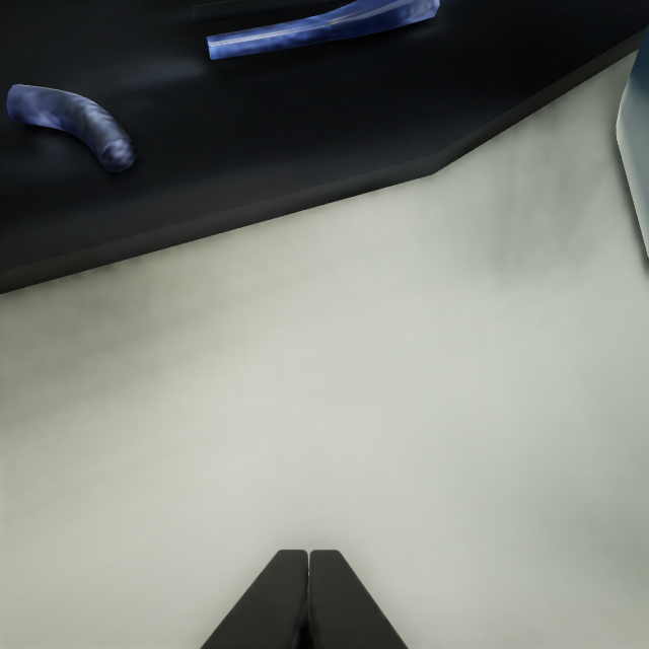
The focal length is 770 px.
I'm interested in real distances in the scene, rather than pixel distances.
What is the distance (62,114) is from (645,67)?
0.12m

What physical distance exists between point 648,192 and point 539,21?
2.57 inches

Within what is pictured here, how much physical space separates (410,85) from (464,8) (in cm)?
3.4

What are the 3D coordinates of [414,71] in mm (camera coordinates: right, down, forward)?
(21, -59, 179)

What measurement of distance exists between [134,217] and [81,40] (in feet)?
0.21

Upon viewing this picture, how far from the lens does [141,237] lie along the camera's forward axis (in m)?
0.15

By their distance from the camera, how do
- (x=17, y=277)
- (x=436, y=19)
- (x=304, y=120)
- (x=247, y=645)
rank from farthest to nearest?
(x=436, y=19), (x=304, y=120), (x=17, y=277), (x=247, y=645)

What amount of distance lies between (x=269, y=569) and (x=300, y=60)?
0.13 meters

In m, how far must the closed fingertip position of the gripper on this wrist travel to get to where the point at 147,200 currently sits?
0.09

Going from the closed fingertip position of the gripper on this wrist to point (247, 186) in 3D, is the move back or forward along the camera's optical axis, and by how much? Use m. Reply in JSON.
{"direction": "forward", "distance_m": 0.050}

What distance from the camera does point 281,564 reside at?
10.0cm

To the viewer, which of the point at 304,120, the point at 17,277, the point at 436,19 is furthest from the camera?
the point at 436,19

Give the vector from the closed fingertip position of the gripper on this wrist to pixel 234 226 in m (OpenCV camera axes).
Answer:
(-0.016, -0.056, 0.050)

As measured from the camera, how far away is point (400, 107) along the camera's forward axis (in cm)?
17.2

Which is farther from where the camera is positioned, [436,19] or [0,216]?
[436,19]

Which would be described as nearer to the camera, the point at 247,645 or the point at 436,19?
the point at 247,645

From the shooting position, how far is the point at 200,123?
0.17 m

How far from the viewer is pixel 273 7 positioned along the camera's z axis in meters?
0.17

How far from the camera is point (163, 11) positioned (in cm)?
19.4

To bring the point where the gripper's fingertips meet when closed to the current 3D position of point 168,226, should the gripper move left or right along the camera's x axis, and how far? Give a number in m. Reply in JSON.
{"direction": "left", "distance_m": 0.028}

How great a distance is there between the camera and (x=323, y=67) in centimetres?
18.1

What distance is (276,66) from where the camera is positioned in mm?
181

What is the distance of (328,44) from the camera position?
0.19 m

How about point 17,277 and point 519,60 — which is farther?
point 519,60

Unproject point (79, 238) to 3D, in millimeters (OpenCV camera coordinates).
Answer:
(-48, -17, 150)

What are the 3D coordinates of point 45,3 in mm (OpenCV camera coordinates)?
(-71, -82, 197)
